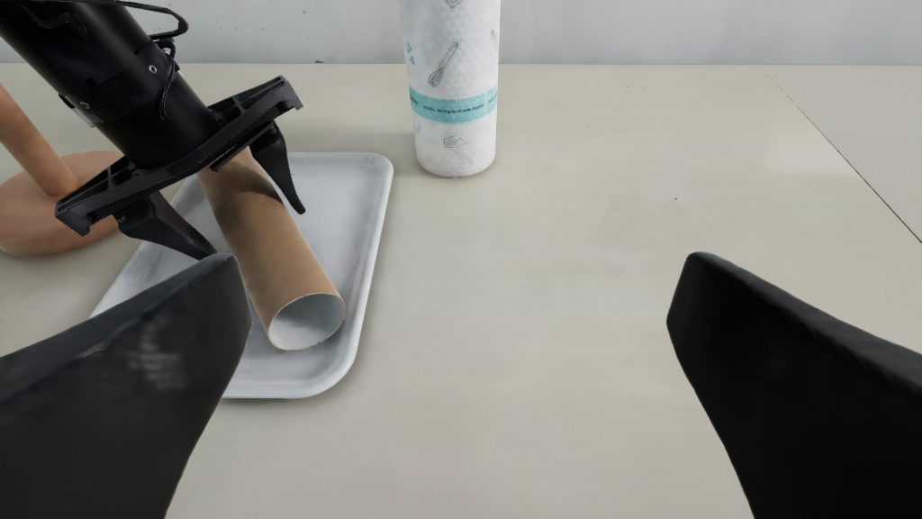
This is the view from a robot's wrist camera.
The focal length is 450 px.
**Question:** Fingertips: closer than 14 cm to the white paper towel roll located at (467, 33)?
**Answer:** No

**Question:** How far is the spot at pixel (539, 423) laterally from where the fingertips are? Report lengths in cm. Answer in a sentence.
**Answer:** Compared with the fingertips, the spot at pixel (539, 423) sits off to the side by 4.8 cm right.

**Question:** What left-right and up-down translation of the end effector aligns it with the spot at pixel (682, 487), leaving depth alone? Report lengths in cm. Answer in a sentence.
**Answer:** Depth aside, aligning with the spot at pixel (682, 487) needs a move of 12.2 cm right and 17.3 cm down.

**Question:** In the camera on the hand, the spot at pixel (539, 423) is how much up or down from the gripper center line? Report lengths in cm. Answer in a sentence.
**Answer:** Seen from the wrist camera, the spot at pixel (539, 423) sits off the gripper axis vertically, at 16.5 cm down.

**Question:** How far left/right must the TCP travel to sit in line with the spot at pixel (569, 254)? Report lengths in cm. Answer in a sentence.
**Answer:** For the fingers to line up with the spot at pixel (569, 254), the hand should shift 8.9 cm right.

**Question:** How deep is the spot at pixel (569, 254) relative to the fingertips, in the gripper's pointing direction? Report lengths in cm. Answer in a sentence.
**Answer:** The approach-axis offset between the TCP and the spot at pixel (569, 254) is 23.1 cm.

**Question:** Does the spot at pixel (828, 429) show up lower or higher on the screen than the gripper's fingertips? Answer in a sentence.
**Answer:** The spot at pixel (828, 429) is lower in the photo.

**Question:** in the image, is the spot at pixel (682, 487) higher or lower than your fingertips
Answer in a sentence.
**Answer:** The spot at pixel (682, 487) is lower in the image.

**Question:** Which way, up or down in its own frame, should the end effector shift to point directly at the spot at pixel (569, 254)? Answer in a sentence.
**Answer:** For pointing at the spot at pixel (569, 254), the required vertical shift in the gripper frame is down.

